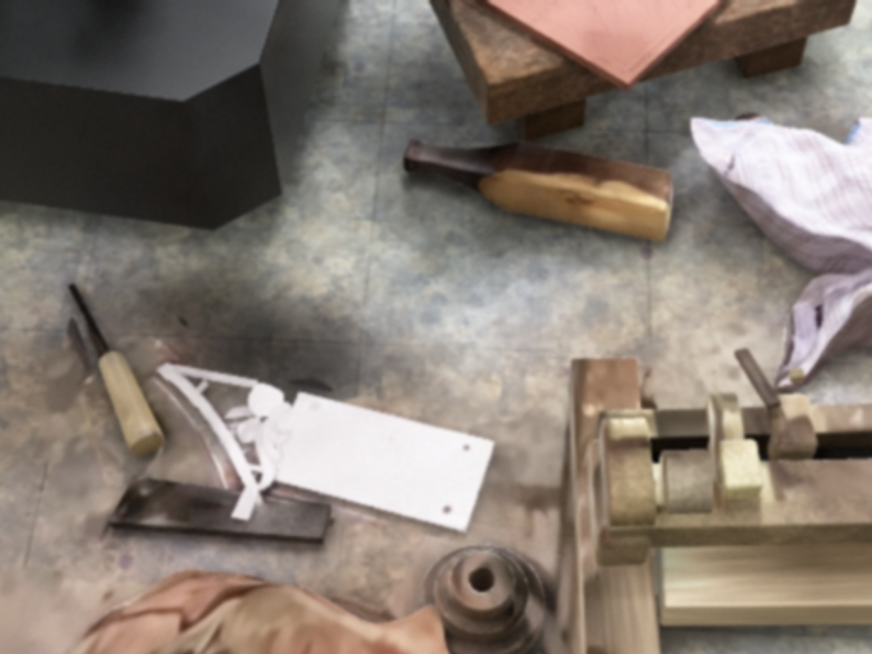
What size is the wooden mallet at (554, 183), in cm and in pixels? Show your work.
True size ≈ 30.8 cm
Endpoints: (405, 154), (671, 207)
Size in pixels = √((671 - 405)² + (207 - 154)²) = 271 px
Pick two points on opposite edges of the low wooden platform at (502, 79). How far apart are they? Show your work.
True size ≈ 10.1 cm
Endpoints: (483, 113), (530, 34)
Size in pixels = √((530 - 483)² + (113 - 34)²) = 92 px
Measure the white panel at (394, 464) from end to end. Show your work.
True size ≈ 21.4 cm
Endpoints: (281, 434), (479, 487)
Size in pixels = √((479 - 281)² + (487 - 434)²) = 205 px
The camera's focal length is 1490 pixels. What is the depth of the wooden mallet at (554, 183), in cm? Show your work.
Depth = focal length · true size / size in pixels = 1490 · 30.8 / 271 = 169.3 cm
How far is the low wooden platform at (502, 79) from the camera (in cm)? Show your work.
Depth = focal length · true size / size in pixels = 1490 · 10.1 / 92 = 163.6 cm
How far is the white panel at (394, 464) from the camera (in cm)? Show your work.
Depth = focal length · true size / size in pixels = 1490 · 21.4 / 205 = 155.5 cm
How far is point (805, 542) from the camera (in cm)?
139.4
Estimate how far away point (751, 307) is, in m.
1.63
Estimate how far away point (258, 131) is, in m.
1.56
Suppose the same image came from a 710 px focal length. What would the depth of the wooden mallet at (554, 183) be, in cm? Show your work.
Depth = focal length · true size / size in pixels = 710 · 30.8 / 271 = 80.7 cm
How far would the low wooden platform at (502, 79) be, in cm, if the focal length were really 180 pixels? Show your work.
Depth = focal length · true size / size in pixels = 180 · 10.1 / 92 = 19.8 cm
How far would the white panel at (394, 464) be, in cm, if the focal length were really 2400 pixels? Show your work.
Depth = focal length · true size / size in pixels = 2400 · 21.4 / 205 = 250.5 cm
